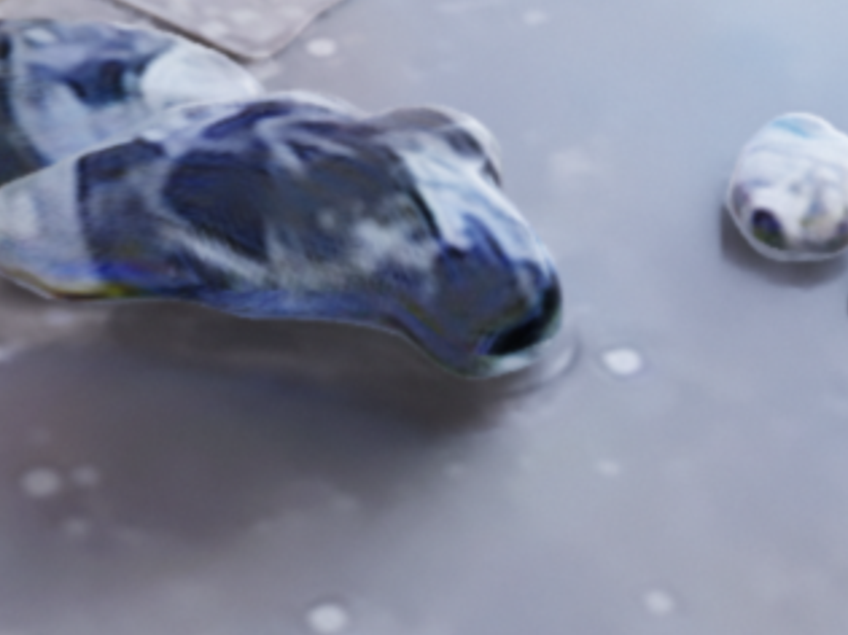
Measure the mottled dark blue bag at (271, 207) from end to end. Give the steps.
Physical span: about 22.4 cm
Opposite edges: (51, 166), (551, 260)
Span in pixels = sqrt((551 - 51)^2 + (260 - 166)^2) = 509 px
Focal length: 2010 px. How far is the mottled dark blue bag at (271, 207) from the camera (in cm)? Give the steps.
Distance = focal length * physical span / span in pixels = 2010 * 22.4 / 509 = 88.5 cm
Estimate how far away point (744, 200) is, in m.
1.007
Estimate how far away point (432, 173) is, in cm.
89.8
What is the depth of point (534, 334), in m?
0.894
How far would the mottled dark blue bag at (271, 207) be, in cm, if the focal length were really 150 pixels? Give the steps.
Distance = focal length * physical span / span in pixels = 150 * 22.4 / 509 = 6.6 cm
